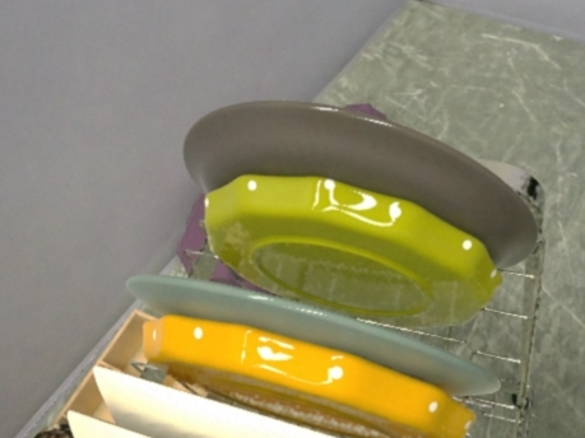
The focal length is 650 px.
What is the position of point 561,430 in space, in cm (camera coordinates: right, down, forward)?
(29.7, 23.4, 71.7)

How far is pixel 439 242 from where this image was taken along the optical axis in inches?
13.81

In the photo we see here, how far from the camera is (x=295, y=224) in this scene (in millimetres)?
363

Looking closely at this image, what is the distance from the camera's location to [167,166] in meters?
0.916

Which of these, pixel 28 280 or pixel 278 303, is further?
pixel 28 280

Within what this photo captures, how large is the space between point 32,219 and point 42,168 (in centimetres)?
6.4

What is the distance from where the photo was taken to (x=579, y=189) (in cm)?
88.6

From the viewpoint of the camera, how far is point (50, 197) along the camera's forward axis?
77.7 cm

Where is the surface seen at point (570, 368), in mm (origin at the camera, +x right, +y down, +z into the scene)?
(323, 174, 752)

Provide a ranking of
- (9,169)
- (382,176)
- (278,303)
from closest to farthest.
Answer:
(278,303), (382,176), (9,169)

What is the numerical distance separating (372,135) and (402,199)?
0.141ft

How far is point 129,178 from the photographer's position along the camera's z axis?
86.7 centimetres

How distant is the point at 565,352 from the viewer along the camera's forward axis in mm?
764

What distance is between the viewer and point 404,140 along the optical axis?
0.318 m

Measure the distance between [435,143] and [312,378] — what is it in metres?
0.126

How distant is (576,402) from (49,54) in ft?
2.268

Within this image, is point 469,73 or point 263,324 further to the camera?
point 469,73
